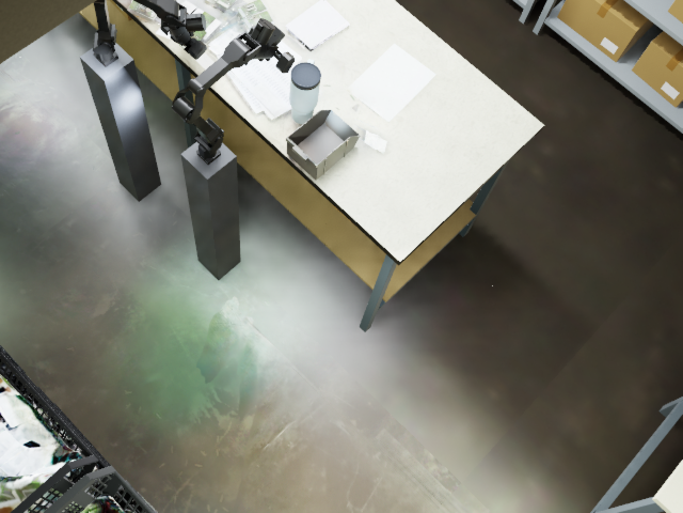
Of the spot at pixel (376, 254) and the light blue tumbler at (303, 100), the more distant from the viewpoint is the spot at pixel (376, 254).
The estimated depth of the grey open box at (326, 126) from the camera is 3.03 m.
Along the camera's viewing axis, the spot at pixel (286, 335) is 3.74 m out.
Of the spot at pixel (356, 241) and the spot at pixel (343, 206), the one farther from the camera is the spot at pixel (356, 241).
